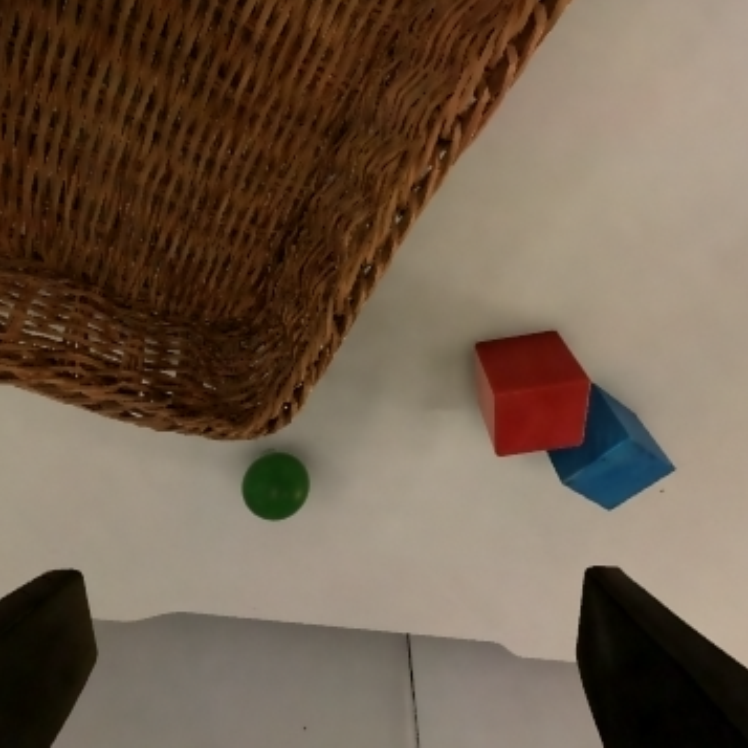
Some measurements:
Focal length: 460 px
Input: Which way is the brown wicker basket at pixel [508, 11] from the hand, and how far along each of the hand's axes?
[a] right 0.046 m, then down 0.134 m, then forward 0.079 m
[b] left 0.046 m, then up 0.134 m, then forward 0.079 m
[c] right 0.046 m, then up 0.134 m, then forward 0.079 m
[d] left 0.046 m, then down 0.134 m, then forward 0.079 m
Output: c
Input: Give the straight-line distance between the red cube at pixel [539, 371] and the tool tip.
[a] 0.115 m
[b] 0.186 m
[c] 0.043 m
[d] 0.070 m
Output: b
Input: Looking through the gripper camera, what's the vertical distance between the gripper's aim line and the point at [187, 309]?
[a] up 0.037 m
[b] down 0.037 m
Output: a
